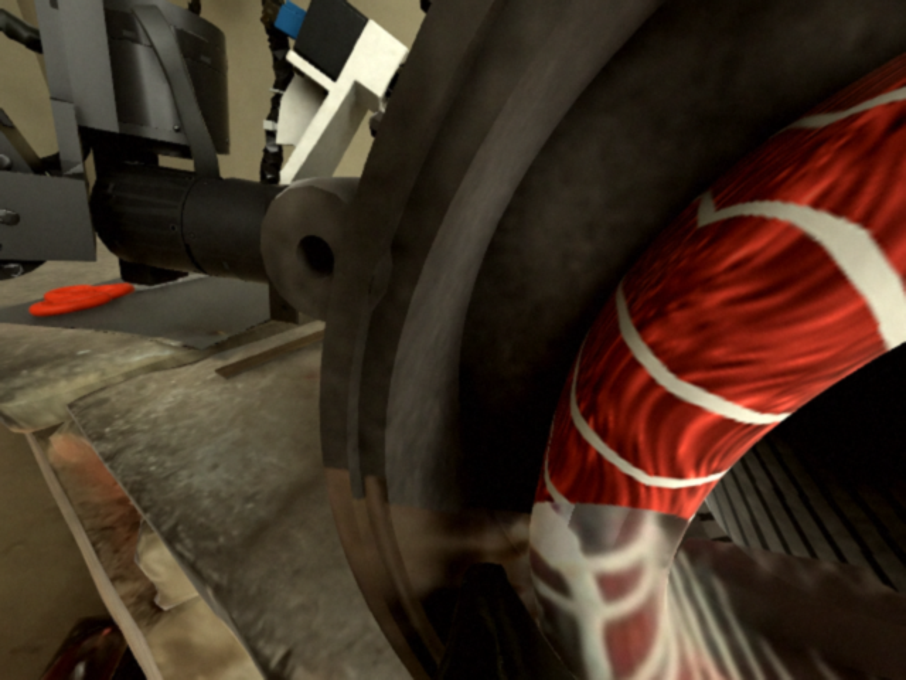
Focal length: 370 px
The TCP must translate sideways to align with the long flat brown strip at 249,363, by 0.205 metres left.
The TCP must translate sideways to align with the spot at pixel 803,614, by 0.079 metres right.
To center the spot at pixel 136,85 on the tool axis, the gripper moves 0.153 metres left and 0.151 metres up.
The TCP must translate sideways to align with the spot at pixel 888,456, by 0.136 metres right.
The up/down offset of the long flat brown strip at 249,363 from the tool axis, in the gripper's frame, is 0.025 metres down.
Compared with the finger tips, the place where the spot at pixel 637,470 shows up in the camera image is higher.
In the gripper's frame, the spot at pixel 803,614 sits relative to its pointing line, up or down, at 0.013 metres down.
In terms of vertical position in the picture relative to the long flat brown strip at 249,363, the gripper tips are further down.
